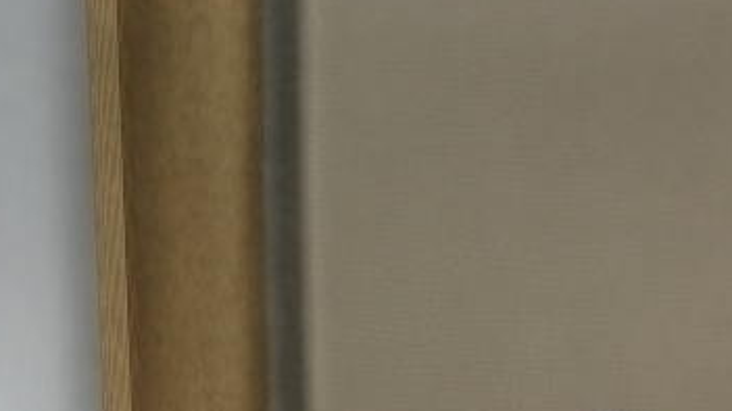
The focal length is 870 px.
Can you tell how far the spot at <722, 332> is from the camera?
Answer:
About 9.7 in.
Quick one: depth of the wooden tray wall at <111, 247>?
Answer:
Its depth is about 8.9 in.
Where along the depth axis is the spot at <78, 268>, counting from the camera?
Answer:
Close to 9.9 in.
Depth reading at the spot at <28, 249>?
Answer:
The depth is 9.8 in.
